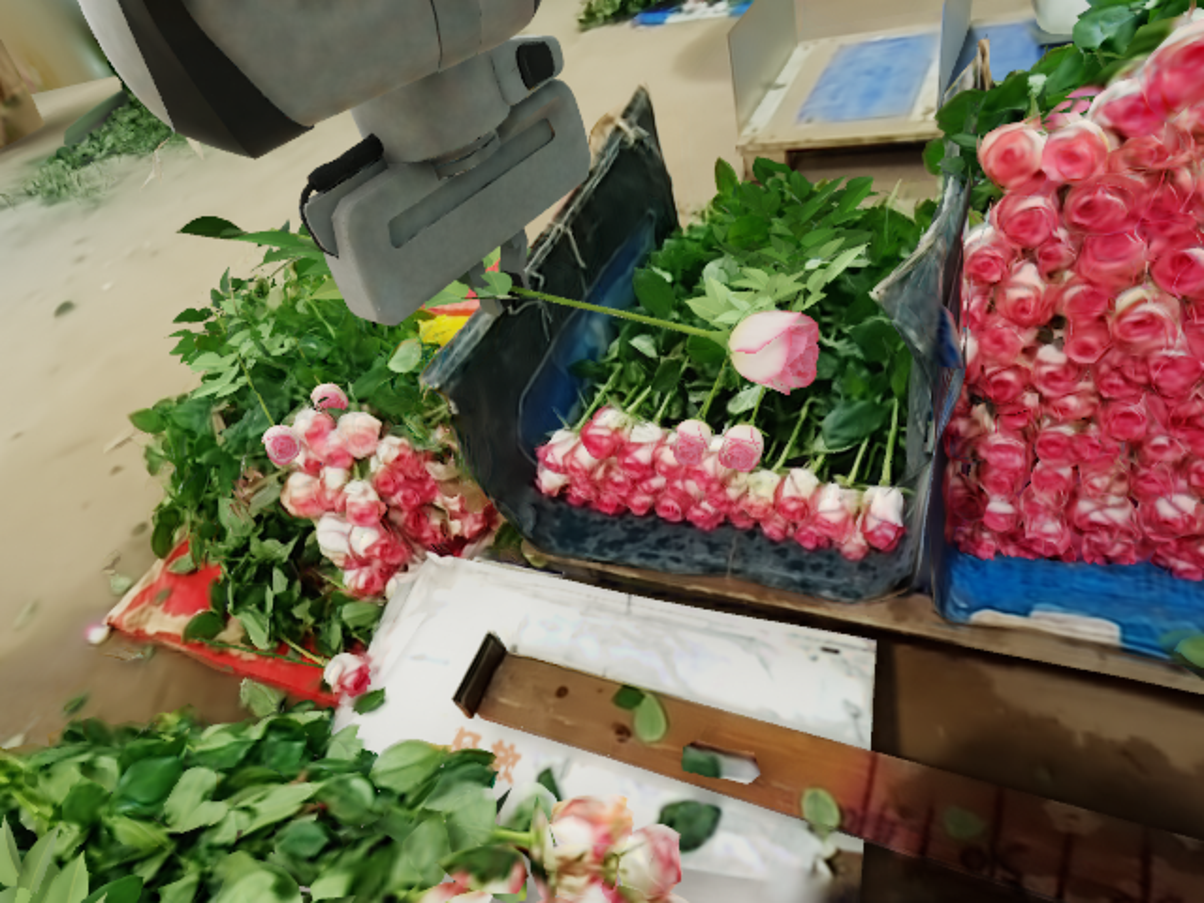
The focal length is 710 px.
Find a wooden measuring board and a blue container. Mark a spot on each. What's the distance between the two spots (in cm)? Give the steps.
Wooden measuring board: pixel (924, 800), depth ≈ 60.6 cm
Blue container: pixel (1014, 597), depth ≈ 63.4 cm
Difference across the image ≈ 19.2 cm
Depth difference = 63.4 - 60.6 = 2.8 cm
Total distance = √(difference across the image² + depth difference²) = √(19.2² + 2.8²) = 19.4 cm
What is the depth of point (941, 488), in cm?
60.6
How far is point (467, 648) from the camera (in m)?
0.851
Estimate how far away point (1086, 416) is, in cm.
54.9
